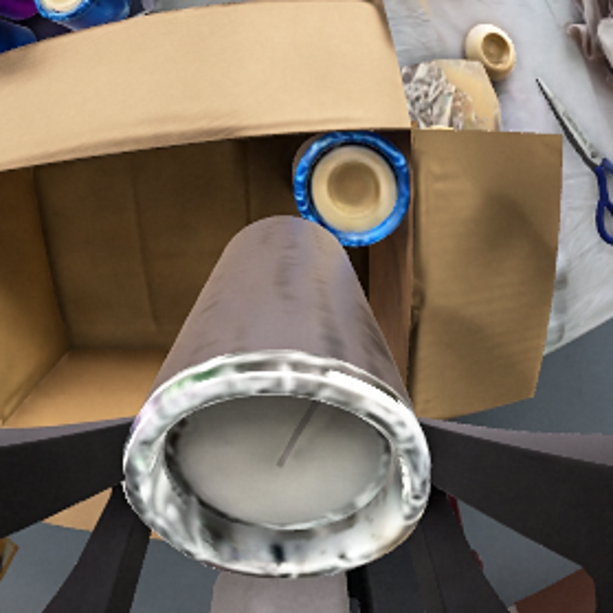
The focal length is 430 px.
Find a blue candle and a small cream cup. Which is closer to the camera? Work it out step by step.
Blue candle: pixel (326, 179), depth ≈ 18.4 cm
Small cream cup: pixel (495, 42), depth ≈ 26.2 cm
Depths: 18.4 < 26.2
Closer: blue candle
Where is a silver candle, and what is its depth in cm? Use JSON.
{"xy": [284, 438], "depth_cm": 6.9}
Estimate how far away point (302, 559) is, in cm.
7.0
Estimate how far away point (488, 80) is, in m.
0.264
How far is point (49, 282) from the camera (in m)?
0.303
